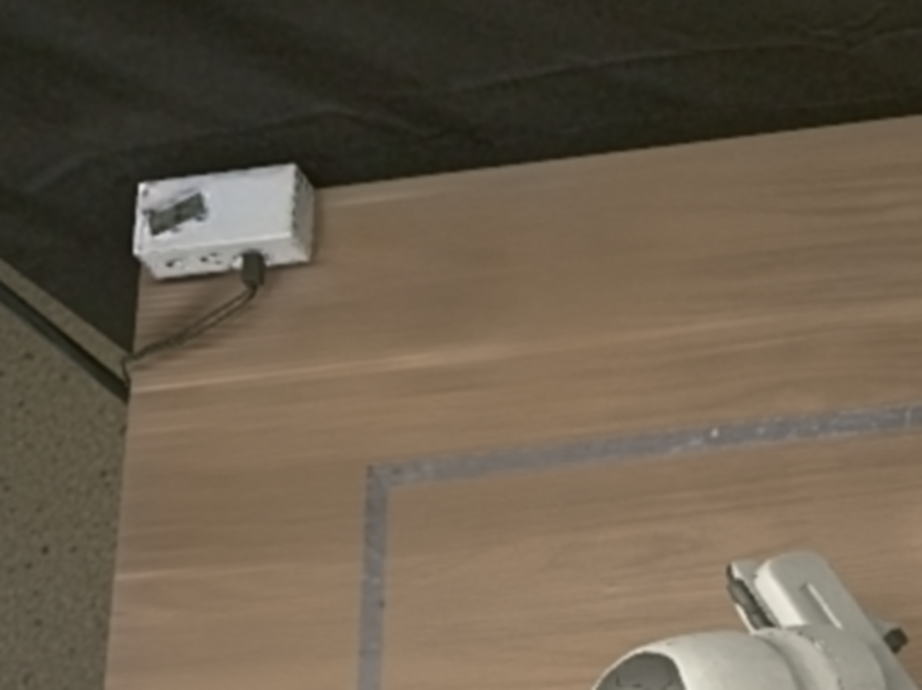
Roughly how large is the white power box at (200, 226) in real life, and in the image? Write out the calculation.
Physical span ≈ 14.9 cm
Opposite edges: (135, 226), (312, 226)
Span in the image = 312 − 135 = 177 px
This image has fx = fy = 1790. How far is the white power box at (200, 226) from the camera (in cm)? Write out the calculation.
Distance from the camera = focal length × physical span / span in the image = 1790 × 14.9 / 177 = 150.7 cm
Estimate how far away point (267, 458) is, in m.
1.485
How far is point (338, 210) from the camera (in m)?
1.553
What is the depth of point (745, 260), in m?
1.470
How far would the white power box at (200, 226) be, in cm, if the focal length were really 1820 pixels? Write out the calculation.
Distance from the camera = focal length × physical span / span in the image = 1820 × 14.9 / 177 = 153.2 cm
